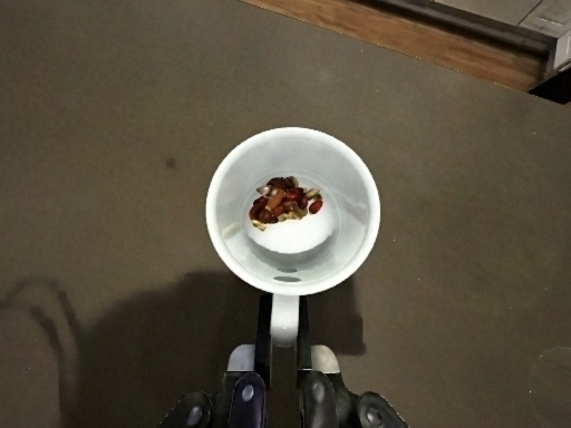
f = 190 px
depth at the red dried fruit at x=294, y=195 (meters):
0.16
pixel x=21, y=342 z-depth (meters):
0.16
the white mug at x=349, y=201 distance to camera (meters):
0.13
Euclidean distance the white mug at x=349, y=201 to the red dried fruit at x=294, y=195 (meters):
0.05
